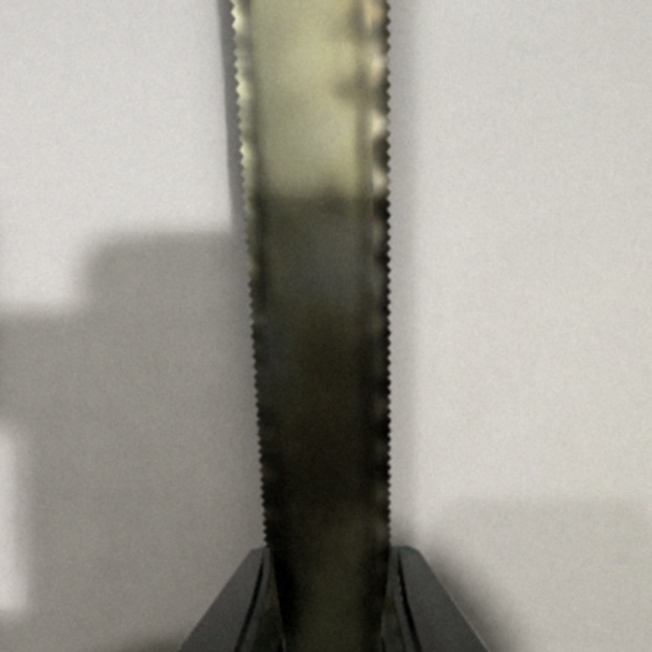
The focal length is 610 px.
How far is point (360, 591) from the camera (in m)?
0.093
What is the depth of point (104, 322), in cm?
10.4
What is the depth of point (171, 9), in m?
0.091
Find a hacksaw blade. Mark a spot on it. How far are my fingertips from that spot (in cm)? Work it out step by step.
Where the fingertips would meet: pixel (328, 584), depth ≈ 9.3 cm
Hacksaw blade: pixel (300, 43), depth ≈ 7.3 cm
Ahead = object depth − fingertip depth = 7.3 − 9.3 = -2.0 cm
Right of the fingertips ≈ -0.3 cm
Down from the fingertips ≈ -7.3 cm
Straight-line distance = √(ahead² + right² + down²) = √((-2.0)² + (-0.3)² + (-7.3)²) = 7.6 cm
